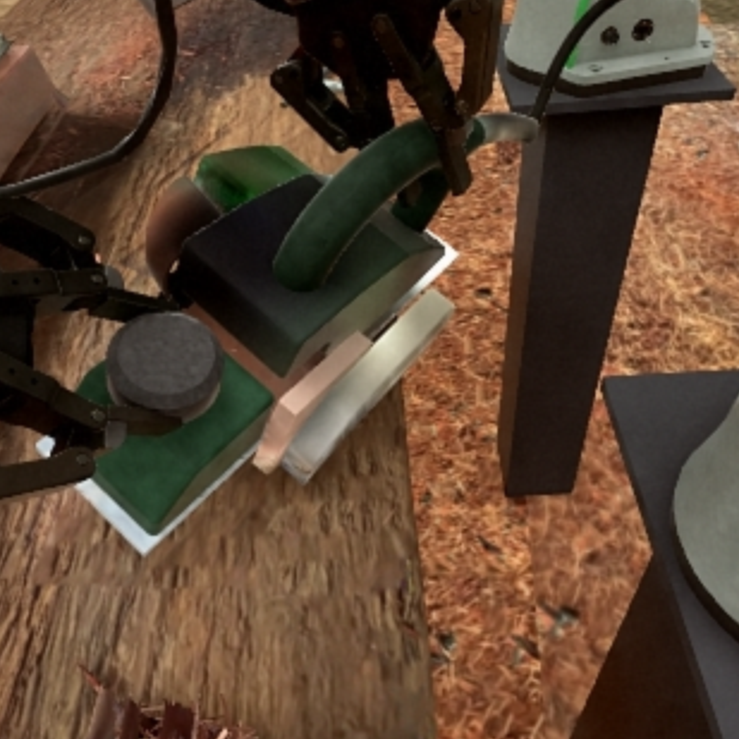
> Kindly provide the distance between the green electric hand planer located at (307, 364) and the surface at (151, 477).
10.6 cm
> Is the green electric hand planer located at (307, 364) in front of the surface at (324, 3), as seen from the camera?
no
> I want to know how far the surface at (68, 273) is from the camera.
29.8 cm
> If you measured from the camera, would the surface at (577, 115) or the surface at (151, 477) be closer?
the surface at (151, 477)
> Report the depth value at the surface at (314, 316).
35.3 cm
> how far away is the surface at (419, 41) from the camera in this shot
33.8 cm
